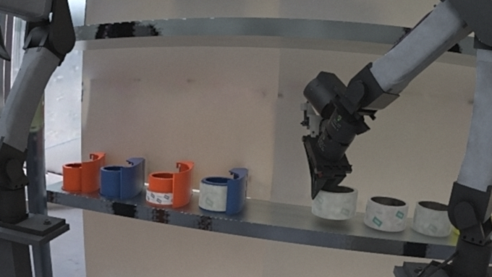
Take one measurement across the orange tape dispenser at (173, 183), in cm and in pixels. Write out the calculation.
Real size ≈ 10.2 cm
Edge pixels: (148, 183), (192, 184)
Size in the image = √((192 - 148)² + (184 - 183)²) = 44 px
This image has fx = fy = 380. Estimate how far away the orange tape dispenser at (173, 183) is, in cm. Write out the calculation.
Distance from the camera = focal length · real size / size in the image = 380 · 10.2 / 44 = 88.1 cm
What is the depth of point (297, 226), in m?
0.73
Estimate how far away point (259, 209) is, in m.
0.83
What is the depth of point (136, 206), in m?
0.83
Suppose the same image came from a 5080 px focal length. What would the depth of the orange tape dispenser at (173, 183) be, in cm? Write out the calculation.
Distance from the camera = focal length · real size / size in the image = 5080 · 10.2 / 44 = 1177.6 cm
